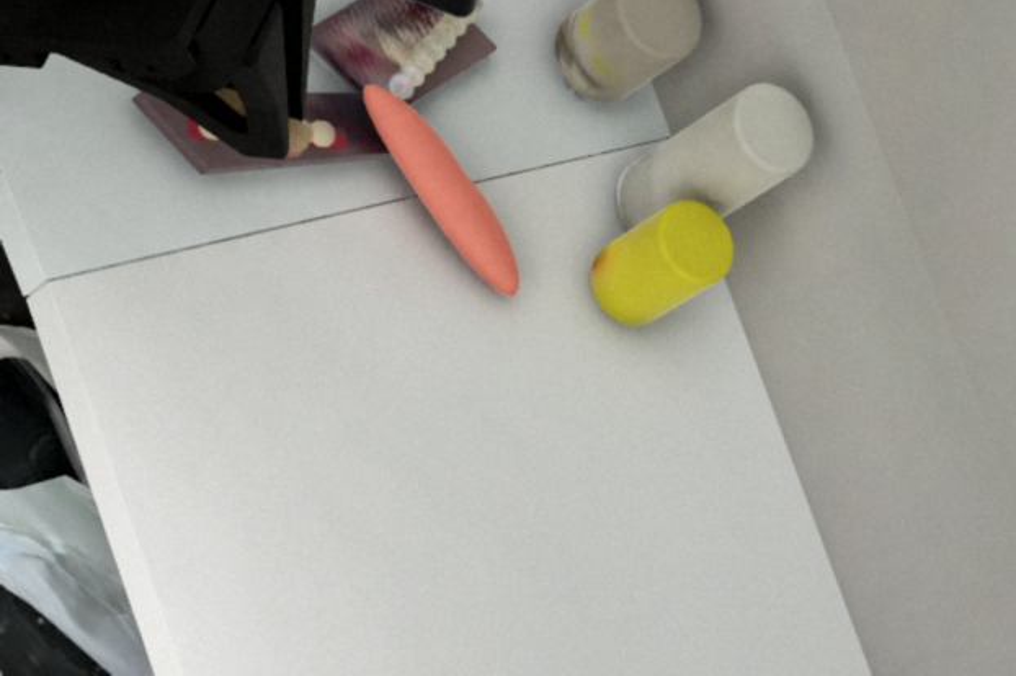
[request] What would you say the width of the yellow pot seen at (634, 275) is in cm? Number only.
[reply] 3
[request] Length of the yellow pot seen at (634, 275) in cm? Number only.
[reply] 5
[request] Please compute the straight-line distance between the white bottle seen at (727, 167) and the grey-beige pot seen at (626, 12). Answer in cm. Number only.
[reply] 6
